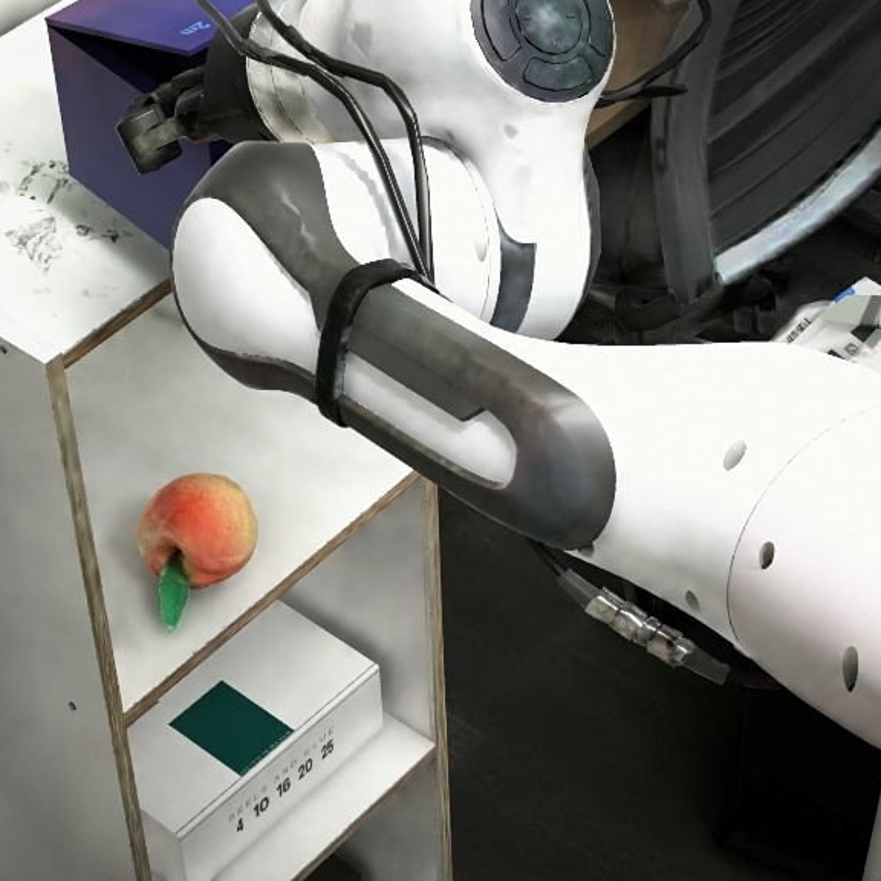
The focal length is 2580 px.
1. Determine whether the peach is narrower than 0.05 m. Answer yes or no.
No.
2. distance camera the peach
Roughly 1.62 m.
